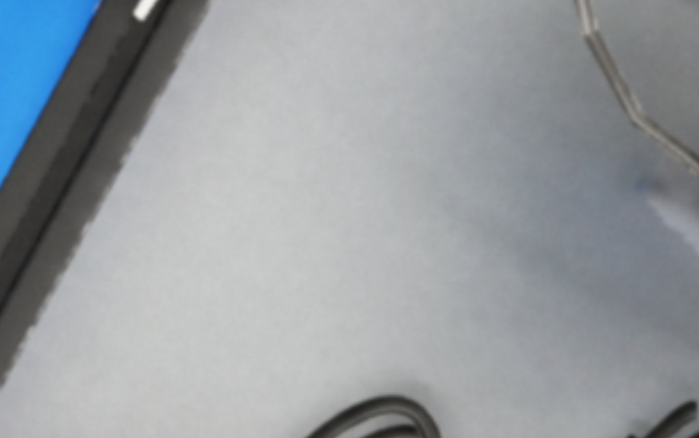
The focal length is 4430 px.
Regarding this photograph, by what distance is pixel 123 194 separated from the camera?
954mm

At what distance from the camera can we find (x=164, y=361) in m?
0.954

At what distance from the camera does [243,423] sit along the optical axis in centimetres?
95.5

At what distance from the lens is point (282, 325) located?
0.957 metres

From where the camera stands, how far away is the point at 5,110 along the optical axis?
0.926 metres

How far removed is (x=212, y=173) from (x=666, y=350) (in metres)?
0.106

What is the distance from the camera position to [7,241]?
0.923 m

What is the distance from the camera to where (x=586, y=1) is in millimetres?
901

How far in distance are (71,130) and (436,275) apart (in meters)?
0.089

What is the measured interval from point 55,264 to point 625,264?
0.129 meters

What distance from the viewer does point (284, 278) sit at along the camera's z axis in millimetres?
958

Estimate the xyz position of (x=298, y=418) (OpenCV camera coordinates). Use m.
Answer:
(-0.011, 0.043, 0.957)

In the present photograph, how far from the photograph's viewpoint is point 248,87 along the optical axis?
37.73 inches

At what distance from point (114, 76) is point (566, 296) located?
112mm

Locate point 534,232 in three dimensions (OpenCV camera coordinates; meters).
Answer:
(0.040, 0.003, 0.965)

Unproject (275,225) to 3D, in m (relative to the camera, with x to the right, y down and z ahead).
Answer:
(-0.016, 0.001, 0.958)
